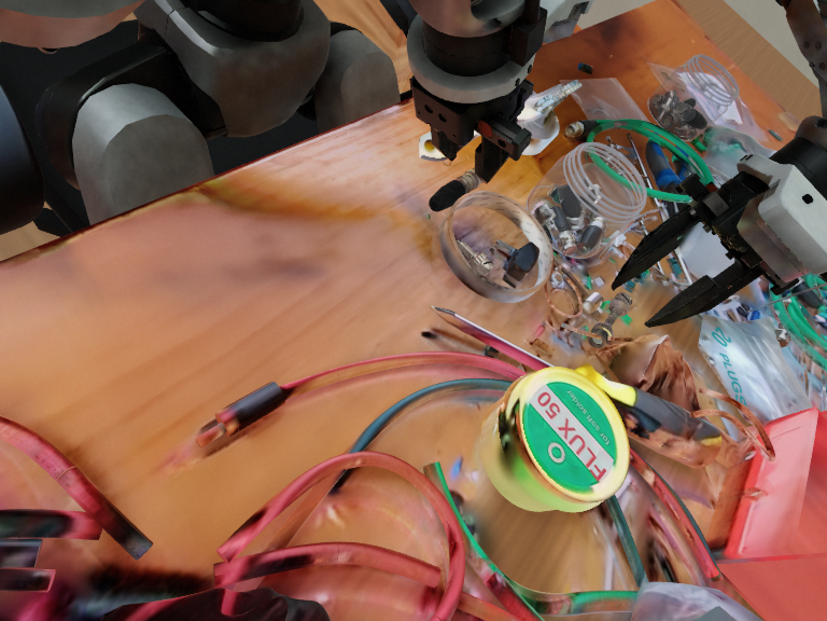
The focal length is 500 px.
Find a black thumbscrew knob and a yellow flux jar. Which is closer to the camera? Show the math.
Black thumbscrew knob: pixel (522, 262), depth ~ 34.9 cm
Yellow flux jar: pixel (493, 422), depth ~ 27.2 cm
Compare the depths: 27.2 < 34.9
Answer: yellow flux jar
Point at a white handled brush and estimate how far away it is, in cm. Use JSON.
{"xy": [540, 109], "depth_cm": 40.9}
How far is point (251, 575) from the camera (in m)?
0.204
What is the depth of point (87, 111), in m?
0.347
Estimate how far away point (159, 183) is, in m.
0.370
